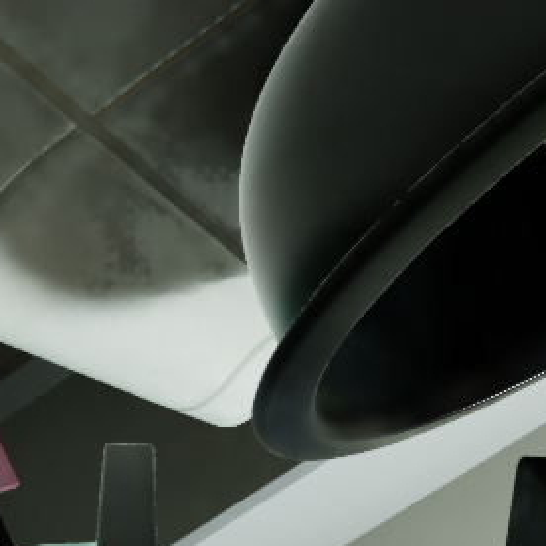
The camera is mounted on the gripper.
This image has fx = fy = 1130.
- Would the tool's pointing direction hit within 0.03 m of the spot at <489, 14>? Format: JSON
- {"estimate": false}
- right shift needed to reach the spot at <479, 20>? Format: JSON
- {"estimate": true}
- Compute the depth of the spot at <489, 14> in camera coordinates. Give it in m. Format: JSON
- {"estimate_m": 0.157}
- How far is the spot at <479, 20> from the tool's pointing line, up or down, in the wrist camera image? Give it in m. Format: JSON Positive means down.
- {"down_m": -0.070}
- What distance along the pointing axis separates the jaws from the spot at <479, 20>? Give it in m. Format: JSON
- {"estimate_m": 0.007}
